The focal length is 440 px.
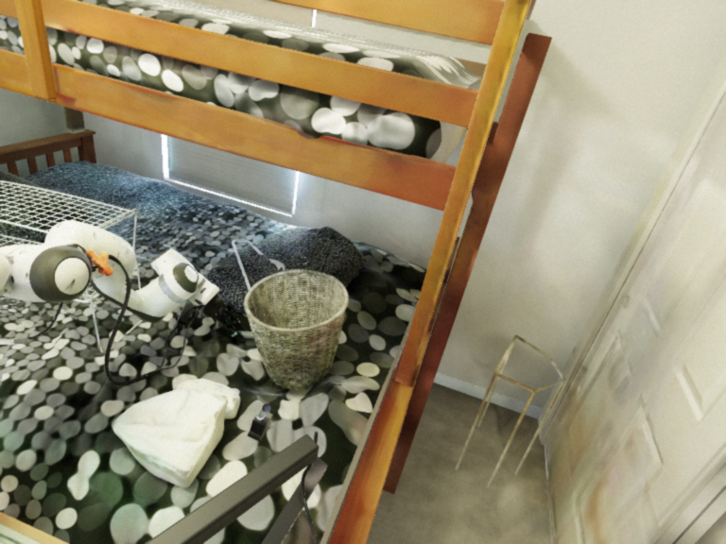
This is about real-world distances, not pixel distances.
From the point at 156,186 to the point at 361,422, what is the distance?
5.789 ft

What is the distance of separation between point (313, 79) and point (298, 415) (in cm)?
82.6

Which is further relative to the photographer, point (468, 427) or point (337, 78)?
point (468, 427)

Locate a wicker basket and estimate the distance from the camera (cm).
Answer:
[295, 354], 114.7 cm

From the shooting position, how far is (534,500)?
1.99m

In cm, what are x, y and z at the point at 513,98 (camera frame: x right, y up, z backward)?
(37.3, 42.9, -109.3)

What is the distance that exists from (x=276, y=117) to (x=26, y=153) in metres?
1.87

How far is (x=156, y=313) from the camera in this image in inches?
47.12

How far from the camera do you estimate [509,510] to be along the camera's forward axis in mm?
1926

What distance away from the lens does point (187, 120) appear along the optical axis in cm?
104.1

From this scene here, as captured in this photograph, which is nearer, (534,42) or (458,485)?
(534,42)

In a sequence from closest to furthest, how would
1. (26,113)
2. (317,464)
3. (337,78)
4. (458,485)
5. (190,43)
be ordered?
(317,464), (337,78), (190,43), (458,485), (26,113)

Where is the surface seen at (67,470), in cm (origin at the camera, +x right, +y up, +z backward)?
(-66.1, -44.5, -98.8)

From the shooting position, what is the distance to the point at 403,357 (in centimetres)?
113.3

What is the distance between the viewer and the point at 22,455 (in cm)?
100.5

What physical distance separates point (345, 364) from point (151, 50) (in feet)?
3.16

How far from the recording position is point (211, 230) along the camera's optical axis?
6.663 feet

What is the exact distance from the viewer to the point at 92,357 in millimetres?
1251
